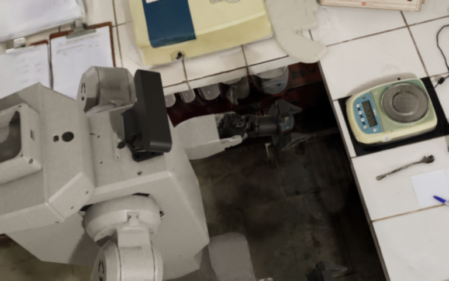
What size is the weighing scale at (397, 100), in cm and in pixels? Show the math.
Actual size ~ 13.7 cm
Edge pixels: (381, 103), (429, 103)
Size in the image = 429 - 381 = 48 px
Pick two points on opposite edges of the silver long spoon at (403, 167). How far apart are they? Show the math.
Actual size ~ 17.5 cm
Edge pixels: (376, 176), (434, 157)
Size in the image = sqrt((434 - 376)**2 + (176 - 157)**2) = 61 px
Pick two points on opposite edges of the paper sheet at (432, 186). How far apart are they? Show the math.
Actual size ~ 9.7 cm
Edge pixels: (429, 172), (436, 204)
Size in the image = sqrt((436 - 429)**2 + (204 - 172)**2) = 33 px
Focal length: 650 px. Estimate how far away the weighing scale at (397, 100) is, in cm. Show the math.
Depth = focal length * actual size / size in the image = 650 * 13.7 / 48 = 185.5 cm
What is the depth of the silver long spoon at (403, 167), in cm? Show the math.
Depth = focal length * actual size / size in the image = 650 * 17.5 / 61 = 186.5 cm
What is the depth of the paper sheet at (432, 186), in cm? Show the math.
Depth = focal length * actual size / size in the image = 650 * 9.7 / 33 = 191.1 cm
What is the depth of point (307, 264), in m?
2.677
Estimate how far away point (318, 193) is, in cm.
281.4
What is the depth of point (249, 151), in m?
2.959
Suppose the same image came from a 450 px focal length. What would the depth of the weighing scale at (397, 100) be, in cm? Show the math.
Depth = focal length * actual size / size in the image = 450 * 13.7 / 48 = 128.4 cm
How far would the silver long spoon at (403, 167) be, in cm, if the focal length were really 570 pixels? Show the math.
Depth = focal length * actual size / size in the image = 570 * 17.5 / 61 = 163.5 cm
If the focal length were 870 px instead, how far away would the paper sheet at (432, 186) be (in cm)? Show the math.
Depth = focal length * actual size / size in the image = 870 * 9.7 / 33 = 255.7 cm
